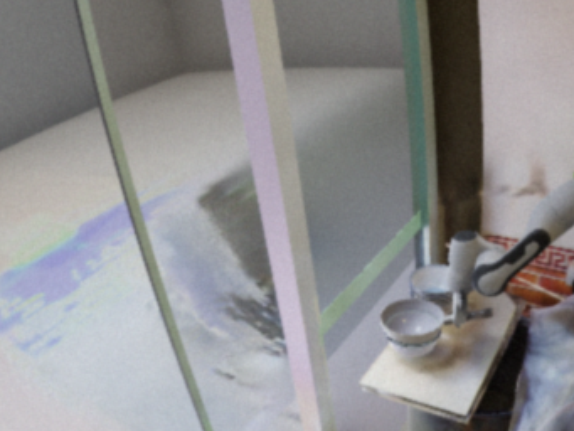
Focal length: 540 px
Q: Say whether point [297, 327] is located less than 230 centimetres from the camera that shot this. Return a boolean.
A: true
Q: Say whether point [517, 415] is located less than 200 centimetres from the camera that shot this. Return a boolean.
A: true
Q: Say whether point [494, 164] is located less than 100 centimetres from the camera that shot this. Return a boolean.
A: false
Q: Say whether point [482, 79] is located less than 130 centimetres from the camera that shot this. Return a boolean.
A: false
Q: Say whether point [551, 223] is located less than 300 centimetres from the camera that shot this. Return a boolean.
A: true
Q: Say whether point [258, 39] is located less than 50 centimetres from the camera that shot this. Return a boolean.
A: false
